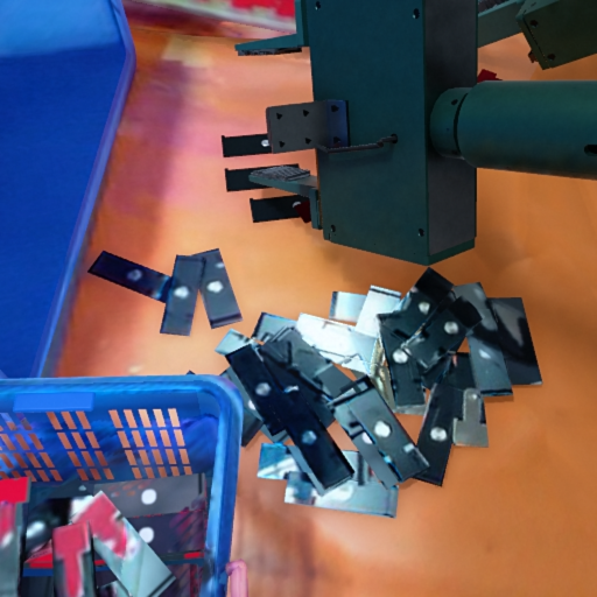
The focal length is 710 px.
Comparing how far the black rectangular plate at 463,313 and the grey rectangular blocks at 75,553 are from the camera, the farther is the black rectangular plate.
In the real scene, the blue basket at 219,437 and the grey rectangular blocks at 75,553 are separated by 10.9 cm, point to point.
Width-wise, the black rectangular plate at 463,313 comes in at 2.1 cm.
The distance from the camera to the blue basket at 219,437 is 32.7 cm.
